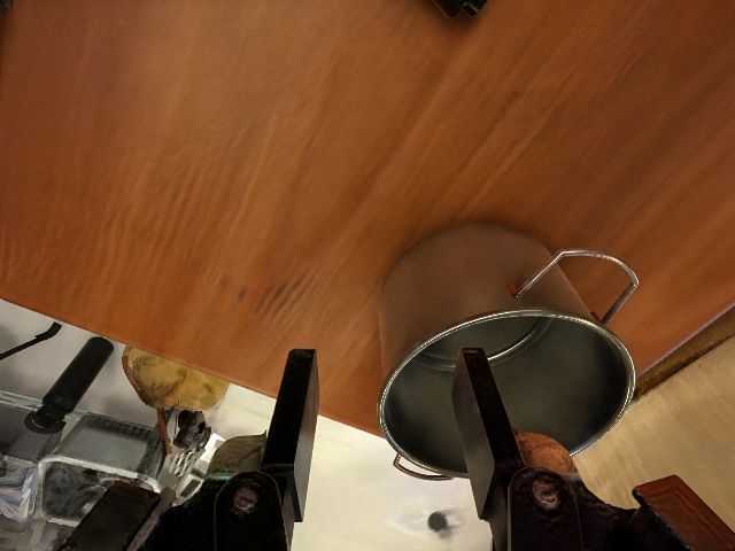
- sideways offset of the silver metal pot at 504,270 from fingertips (inches; use signs: + is right): 1.8
- the spot at 544,7 left/right from fingers (inches; count right as positive): 2.2
- the spot at 198,0 L/R of the gripper: left
- side shift to align with the spot at 734,95 (inches; count right as positive): 5.4
- remaining stroke from fingertips to the spot at 734,95 (inches): 3.4
- the silver metal pot forward offset from the gripper tips along the approach axis (inches): 1.8
